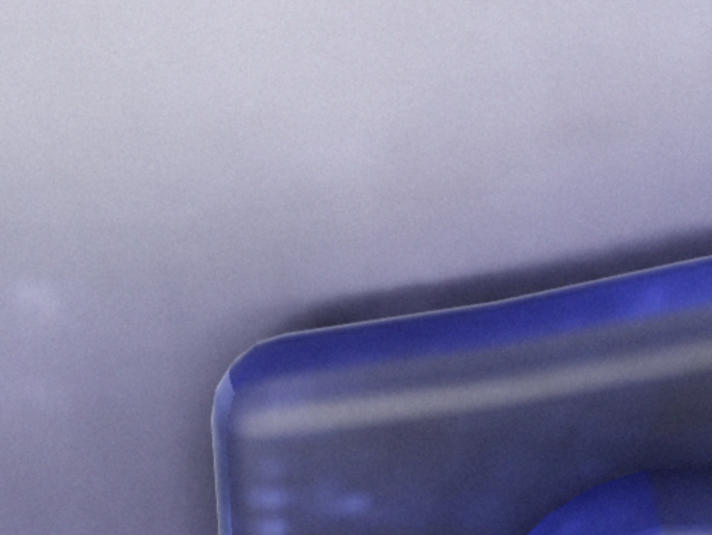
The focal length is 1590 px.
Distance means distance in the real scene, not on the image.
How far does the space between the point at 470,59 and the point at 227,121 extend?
1.8cm

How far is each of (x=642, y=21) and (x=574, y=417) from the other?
2.8 cm

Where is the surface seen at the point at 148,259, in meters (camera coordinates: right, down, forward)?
(-0.016, -0.001, 0.120)

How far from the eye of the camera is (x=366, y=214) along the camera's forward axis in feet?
0.387

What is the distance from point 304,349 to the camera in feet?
0.371

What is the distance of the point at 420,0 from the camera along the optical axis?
0.112 metres

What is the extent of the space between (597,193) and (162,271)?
0.033 m

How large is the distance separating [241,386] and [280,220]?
0.044ft

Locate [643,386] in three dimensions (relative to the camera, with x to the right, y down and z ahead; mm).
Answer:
(20, 8, 109)

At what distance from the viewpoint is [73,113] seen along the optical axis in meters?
0.116

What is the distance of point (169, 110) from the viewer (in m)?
0.116

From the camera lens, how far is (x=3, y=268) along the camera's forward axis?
4.77 inches

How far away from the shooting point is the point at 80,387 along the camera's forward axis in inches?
4.91

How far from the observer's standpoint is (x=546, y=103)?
0.114 metres

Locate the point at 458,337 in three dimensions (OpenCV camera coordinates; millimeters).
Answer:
(7, 5, 111)

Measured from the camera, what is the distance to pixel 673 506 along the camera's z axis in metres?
0.106
